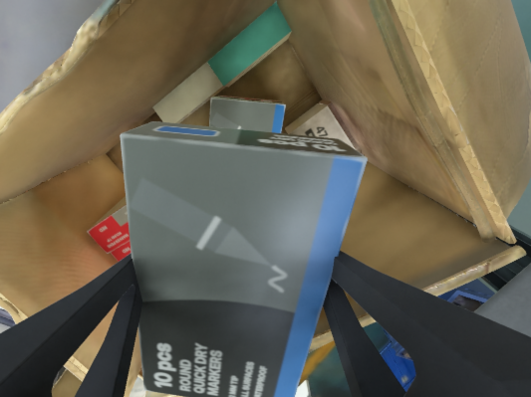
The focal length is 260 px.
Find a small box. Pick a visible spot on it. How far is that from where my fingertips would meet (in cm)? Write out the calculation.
Where the fingertips would meet: pixel (228, 256), depth ≈ 11.8 cm
Small box: pixel (221, 64), depth ≈ 29.8 cm
Forward = object depth - fingertip depth = 29.8 - 11.8 = 18.0 cm
Right of the fingertips ≈ -0.8 cm
Down from the fingertips ≈ -17.9 cm
Total distance = sqrt(forward^2 + right^2 + down^2) = sqrt(18.0^2 + (-0.8)^2 + (-17.9)^2) = 25.4 cm
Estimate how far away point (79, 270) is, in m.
0.262
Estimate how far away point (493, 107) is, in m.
0.144
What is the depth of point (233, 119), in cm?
27.8
